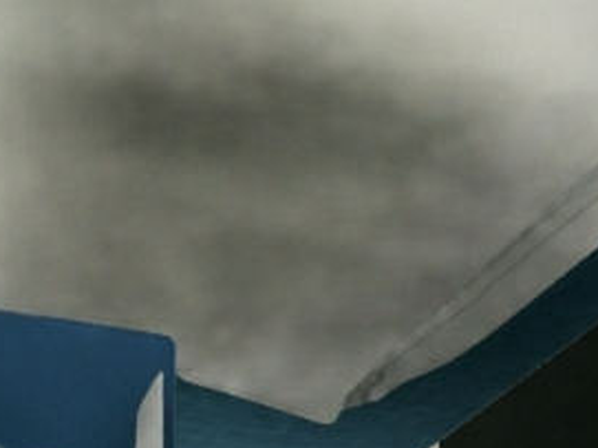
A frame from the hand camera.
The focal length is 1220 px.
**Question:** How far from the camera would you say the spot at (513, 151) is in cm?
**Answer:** Depth: 29.0 cm.

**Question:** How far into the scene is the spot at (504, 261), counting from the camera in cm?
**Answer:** I'd say 34.4 cm.

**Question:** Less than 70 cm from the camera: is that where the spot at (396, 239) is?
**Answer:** Yes

